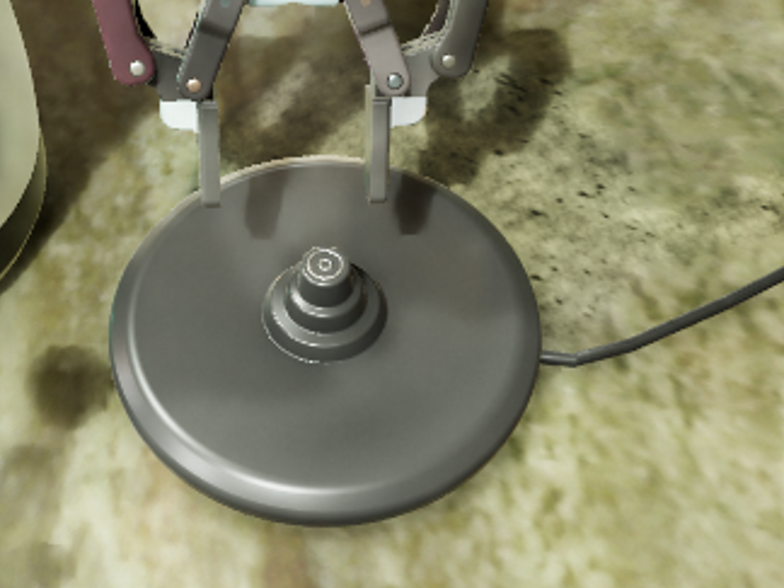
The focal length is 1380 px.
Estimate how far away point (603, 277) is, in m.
0.537
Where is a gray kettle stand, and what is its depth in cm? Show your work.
Pixel: (349, 366)
Opposite edges: (109, 341), (541, 341)
Size in the image = 541 - 109 = 432 px
Actual size ~ 15.8 cm
Distance from the camera = focal length * actual size / size in the image = 1380 * 15.8 / 432 = 50.5 cm
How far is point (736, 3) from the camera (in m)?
0.634
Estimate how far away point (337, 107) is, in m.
0.592
